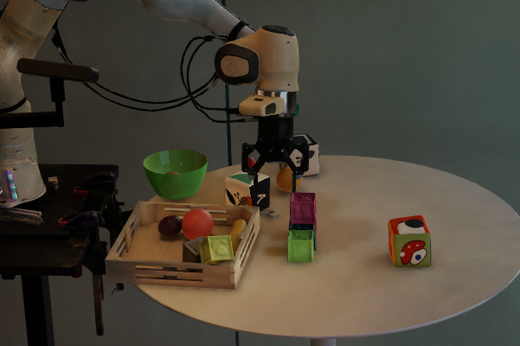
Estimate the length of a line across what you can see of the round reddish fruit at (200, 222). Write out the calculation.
Physical size ≈ 7.0 cm
Edge pixels: (181, 226), (212, 220)
Size in pixels = sqrt((212 - 181)^2 + (226 - 220)^2) = 32 px
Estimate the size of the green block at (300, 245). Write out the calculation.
Physical size ≈ 7.2 cm
Edge pixels: (300, 230), (300, 262)
Size in pixels = 262 - 230 = 32 px
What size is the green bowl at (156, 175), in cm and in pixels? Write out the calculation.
Physical size ≈ 13.7 cm
Edge pixels: (146, 174), (204, 174)
Size in pixels = 204 - 146 = 58 px
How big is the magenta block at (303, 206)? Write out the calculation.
Physical size ≈ 7.2 cm
Edge pixels: (303, 193), (303, 224)
Size in pixels = 224 - 193 = 31 px
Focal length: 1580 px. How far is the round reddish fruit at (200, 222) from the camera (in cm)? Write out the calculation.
Distance from the camera = focal length * physical size / size in pixels = 1580 * 7.0 / 32 = 345.6 cm
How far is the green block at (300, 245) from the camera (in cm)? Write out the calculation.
Distance from the camera = focal length * physical size / size in pixels = 1580 * 7.2 / 32 = 355.5 cm
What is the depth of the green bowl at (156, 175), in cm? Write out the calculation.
Distance from the camera = focal length * physical size / size in pixels = 1580 * 13.7 / 58 = 373.2 cm
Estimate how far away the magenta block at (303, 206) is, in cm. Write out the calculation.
Distance from the camera = focal length * physical size / size in pixels = 1580 * 7.2 / 31 = 367.0 cm
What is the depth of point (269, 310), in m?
3.234
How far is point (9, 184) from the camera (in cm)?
368.9
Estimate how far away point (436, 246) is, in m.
3.470
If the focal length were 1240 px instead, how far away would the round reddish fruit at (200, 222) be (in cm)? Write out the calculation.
Distance from the camera = focal length * physical size / size in pixels = 1240 * 7.0 / 32 = 271.2 cm
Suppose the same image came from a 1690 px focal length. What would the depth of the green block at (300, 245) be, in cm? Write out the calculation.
Distance from the camera = focal length * physical size / size in pixels = 1690 * 7.2 / 32 = 380.2 cm
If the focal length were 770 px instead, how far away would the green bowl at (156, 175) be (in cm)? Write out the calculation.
Distance from the camera = focal length * physical size / size in pixels = 770 * 13.7 / 58 = 181.9 cm
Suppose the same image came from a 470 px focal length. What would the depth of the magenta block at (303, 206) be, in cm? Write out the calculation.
Distance from the camera = focal length * physical size / size in pixels = 470 * 7.2 / 31 = 109.2 cm
